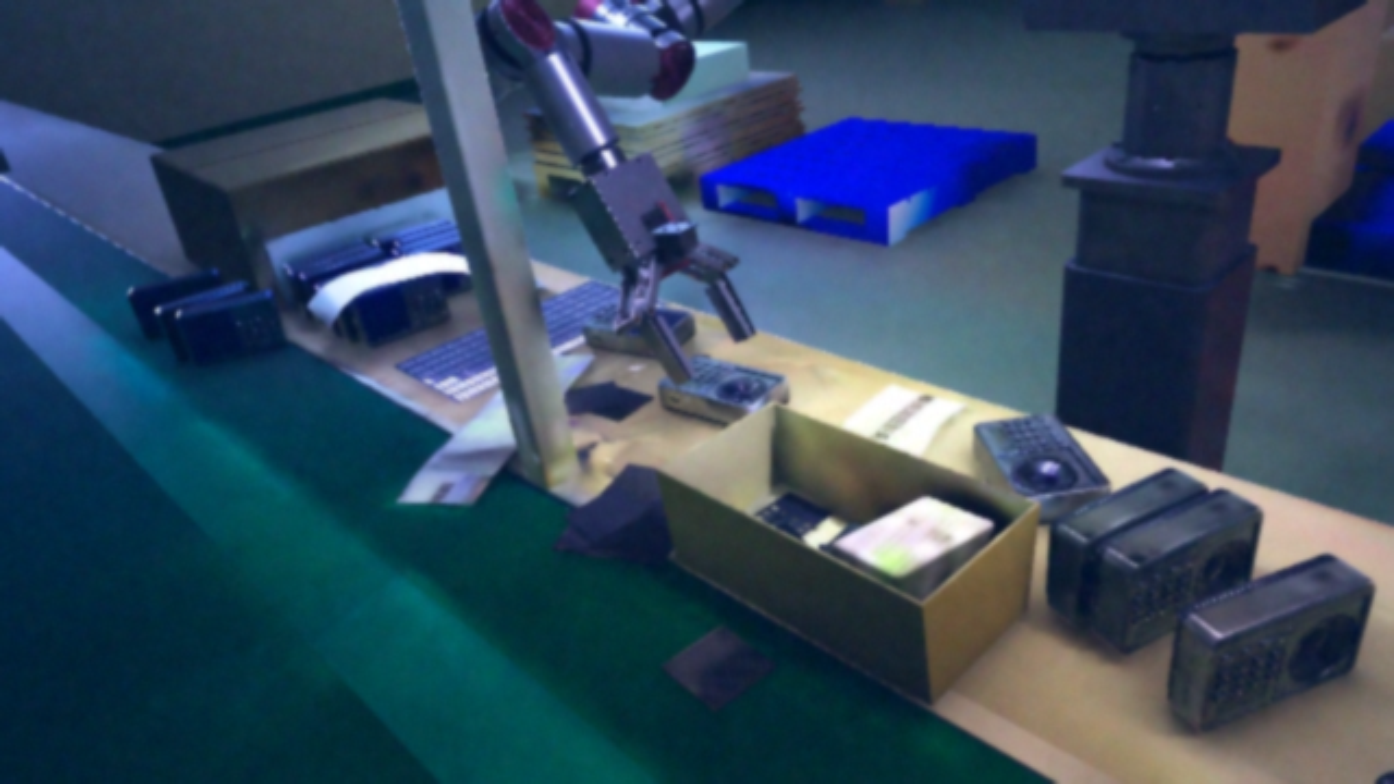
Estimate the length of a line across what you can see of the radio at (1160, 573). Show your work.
Physical size: about 12.0 cm
Opposite edges: (1089, 612), (1262, 519)
Apparent size = sqrt((1262 - 1089)^2 + (612 - 519)^2) = 196 px
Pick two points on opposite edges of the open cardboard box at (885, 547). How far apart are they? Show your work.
Physical size: about 24.9 cm
Opposite edges: (699, 442), (1014, 621)
Apparent size = sqrt((1014 - 699)^2 + (621 - 442)^2) = 362 px
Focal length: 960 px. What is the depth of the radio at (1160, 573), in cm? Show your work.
Distance from the camera = focal length * physical size / apparent size = 960 * 12.0 / 196 = 58.8 cm
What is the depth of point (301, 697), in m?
0.639
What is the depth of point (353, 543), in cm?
79.0
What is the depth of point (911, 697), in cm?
57.5
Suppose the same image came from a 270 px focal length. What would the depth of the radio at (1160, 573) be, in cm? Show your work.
Distance from the camera = focal length * physical size / apparent size = 270 * 12.0 / 196 = 16.5 cm
